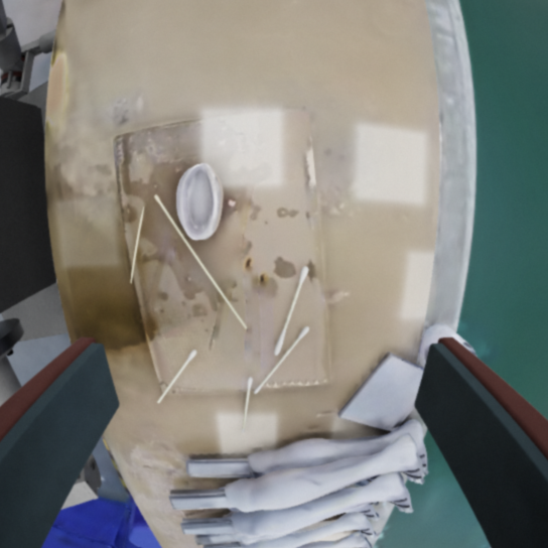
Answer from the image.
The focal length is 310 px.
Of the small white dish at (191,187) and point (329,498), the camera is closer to the small white dish at (191,187).
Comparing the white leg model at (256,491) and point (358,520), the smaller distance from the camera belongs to the white leg model at (256,491).
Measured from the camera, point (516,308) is 23.7 centimetres away.
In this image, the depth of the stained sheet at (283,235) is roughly 20.5 centimetres.
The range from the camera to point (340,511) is 20.9 centimetres.
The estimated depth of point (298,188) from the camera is 19.7 centimetres.
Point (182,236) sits 20.1 centimetres from the camera.
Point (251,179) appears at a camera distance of 19.5 centimetres.
